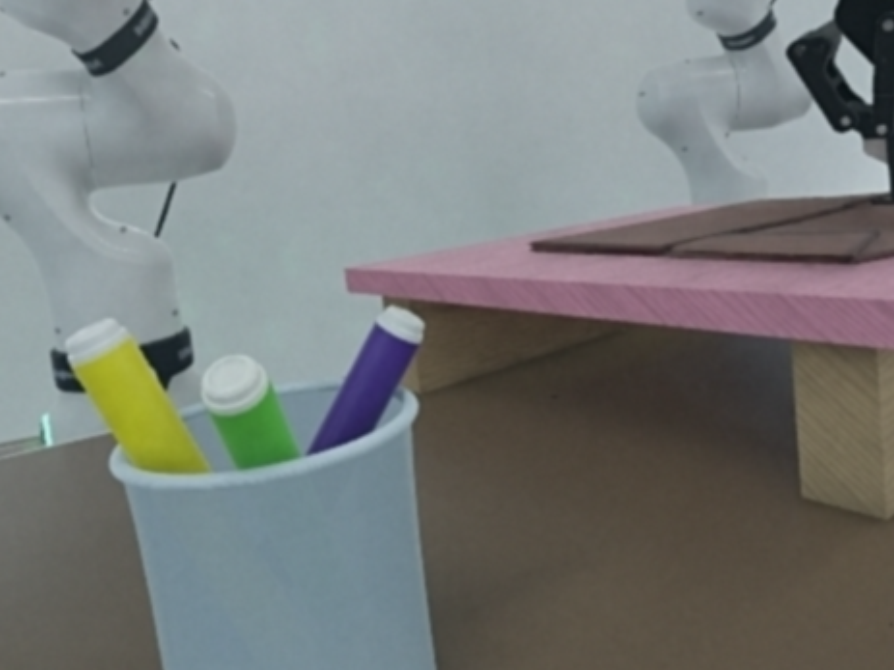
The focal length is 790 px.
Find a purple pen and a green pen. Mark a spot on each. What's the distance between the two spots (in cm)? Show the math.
Purple pen: pixel (392, 348), depth ~ 25.3 cm
Green pen: pixel (255, 423), depth ~ 19.8 cm
Gap across the image ~ 3.0 cm
Depth gap = 25.3 - 19.8 = 5.5 cm
Distance = sqrt(gap across the image**2 + depth gap**2) = sqrt(3.0**2 + 5.5**2) = 6.3 cm
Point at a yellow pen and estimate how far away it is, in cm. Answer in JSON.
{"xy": [130, 389], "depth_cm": 21.4}
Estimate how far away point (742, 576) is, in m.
0.314
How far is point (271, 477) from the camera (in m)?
0.202
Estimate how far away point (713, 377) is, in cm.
58.6
